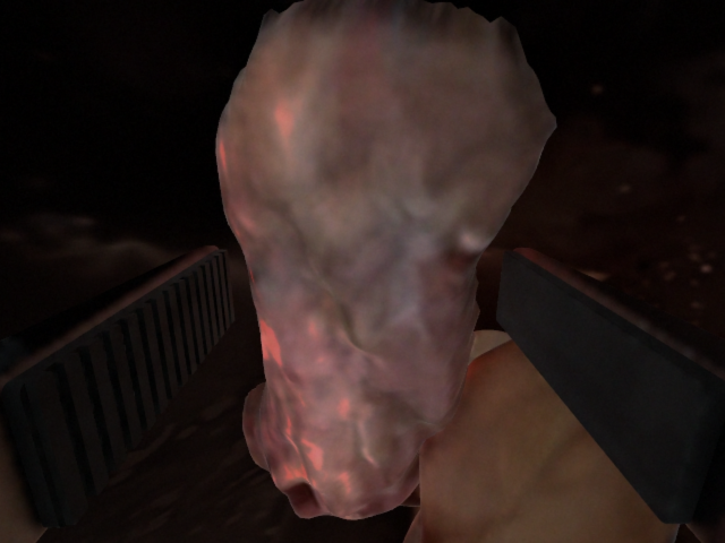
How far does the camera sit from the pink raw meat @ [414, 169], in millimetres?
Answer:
81 millimetres
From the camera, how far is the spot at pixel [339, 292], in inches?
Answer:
3.7 inches
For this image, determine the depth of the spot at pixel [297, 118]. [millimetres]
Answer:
84 millimetres
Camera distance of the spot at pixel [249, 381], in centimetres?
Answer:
19.3 centimetres
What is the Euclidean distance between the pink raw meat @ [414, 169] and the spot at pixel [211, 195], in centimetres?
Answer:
9.4 centimetres
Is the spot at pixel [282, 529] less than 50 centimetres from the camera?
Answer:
Yes
